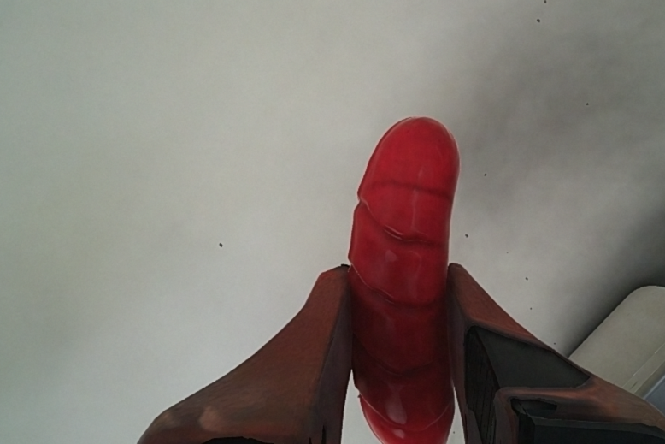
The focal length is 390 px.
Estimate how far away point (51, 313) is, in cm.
20.5
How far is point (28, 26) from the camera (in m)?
0.21
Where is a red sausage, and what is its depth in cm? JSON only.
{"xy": [426, 175], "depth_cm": 10.2}
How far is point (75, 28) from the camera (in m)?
0.21
